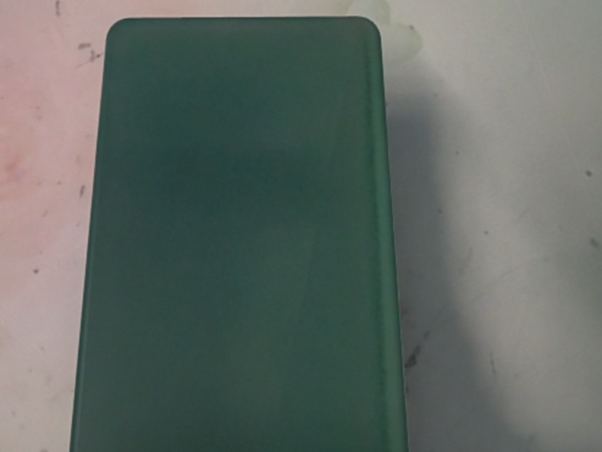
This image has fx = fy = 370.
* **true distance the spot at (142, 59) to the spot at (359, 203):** 6 cm.
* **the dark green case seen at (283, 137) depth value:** 9 cm.
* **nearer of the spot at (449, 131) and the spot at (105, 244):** The spot at (105, 244).
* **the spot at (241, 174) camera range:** 9 cm.
